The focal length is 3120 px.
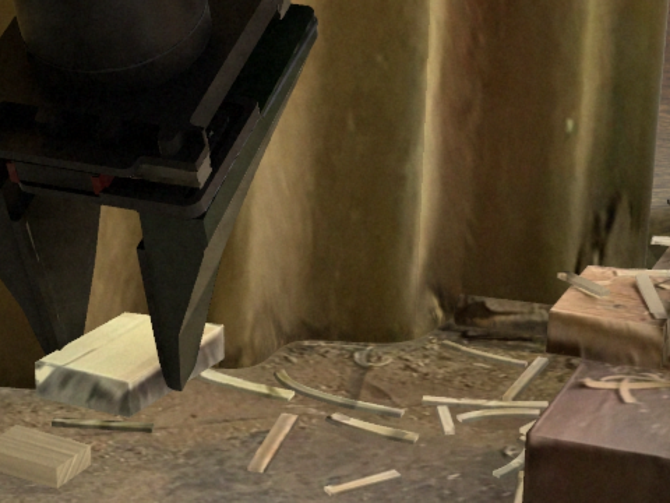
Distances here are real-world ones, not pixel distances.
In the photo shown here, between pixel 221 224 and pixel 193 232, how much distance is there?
0.02 metres

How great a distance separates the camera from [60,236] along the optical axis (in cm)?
97.3

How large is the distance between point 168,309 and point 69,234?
1.95 inches

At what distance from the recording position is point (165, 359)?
96.7 cm

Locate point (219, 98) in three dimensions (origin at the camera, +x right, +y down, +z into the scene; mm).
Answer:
(-34, -46, 933)

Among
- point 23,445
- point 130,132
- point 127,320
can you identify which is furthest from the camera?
point 23,445

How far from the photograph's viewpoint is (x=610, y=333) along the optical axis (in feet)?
3.56

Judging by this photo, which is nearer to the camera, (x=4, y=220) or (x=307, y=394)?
(x=4, y=220)

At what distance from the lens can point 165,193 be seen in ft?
3.01

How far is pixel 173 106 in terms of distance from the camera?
920 millimetres

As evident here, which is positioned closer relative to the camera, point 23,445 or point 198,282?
point 198,282

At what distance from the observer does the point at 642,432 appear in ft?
3.40

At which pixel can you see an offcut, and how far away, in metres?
(70,376), 0.971 metres

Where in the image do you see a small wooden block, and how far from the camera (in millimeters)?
(32,450), 1234 millimeters

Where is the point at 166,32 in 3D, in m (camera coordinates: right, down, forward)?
(-0.050, -0.064, 0.919)

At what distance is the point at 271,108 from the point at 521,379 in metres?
0.39

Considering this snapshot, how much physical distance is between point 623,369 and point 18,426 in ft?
0.94

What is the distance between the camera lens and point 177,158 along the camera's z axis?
911mm

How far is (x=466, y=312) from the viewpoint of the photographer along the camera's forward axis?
4.463 feet
